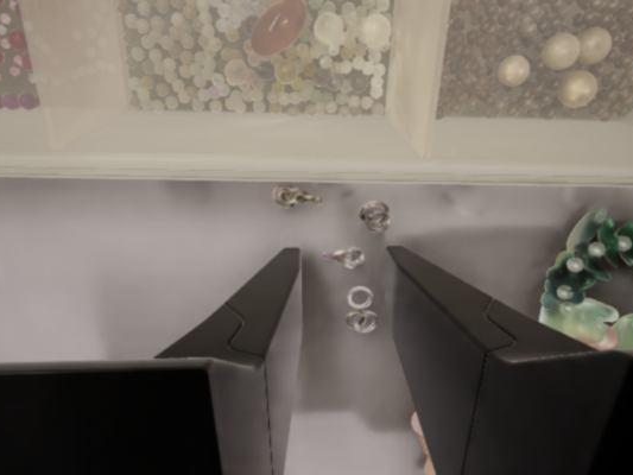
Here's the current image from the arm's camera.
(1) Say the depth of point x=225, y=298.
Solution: 125 mm from the camera.
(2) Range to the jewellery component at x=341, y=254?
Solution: Close to 117 mm.
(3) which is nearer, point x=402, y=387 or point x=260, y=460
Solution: Point x=260, y=460 is closer to the camera.
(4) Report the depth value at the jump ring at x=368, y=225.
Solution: Approximately 113 mm.
